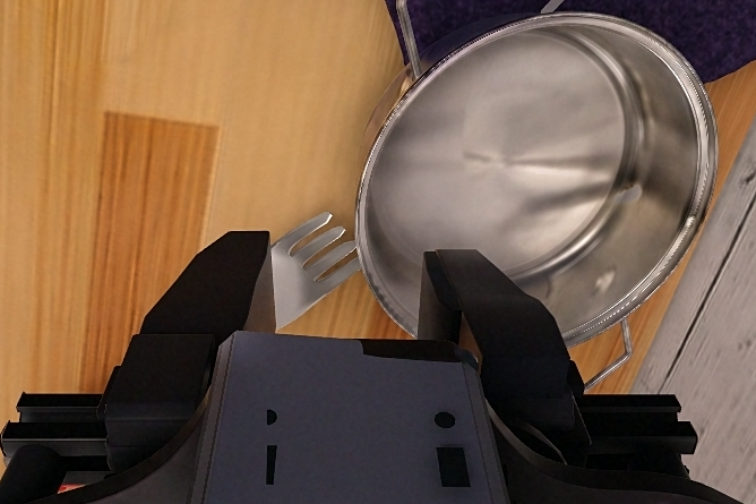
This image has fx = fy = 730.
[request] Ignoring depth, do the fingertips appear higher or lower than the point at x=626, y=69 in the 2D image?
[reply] lower
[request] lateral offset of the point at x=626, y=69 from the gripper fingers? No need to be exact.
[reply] 8 cm to the right
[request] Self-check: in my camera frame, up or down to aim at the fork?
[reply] down
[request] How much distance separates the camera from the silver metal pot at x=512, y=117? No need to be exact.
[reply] 22 cm
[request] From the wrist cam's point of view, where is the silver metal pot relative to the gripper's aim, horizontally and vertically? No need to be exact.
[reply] 5 cm to the right; 0 cm up
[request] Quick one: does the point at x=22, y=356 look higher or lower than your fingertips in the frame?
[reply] lower
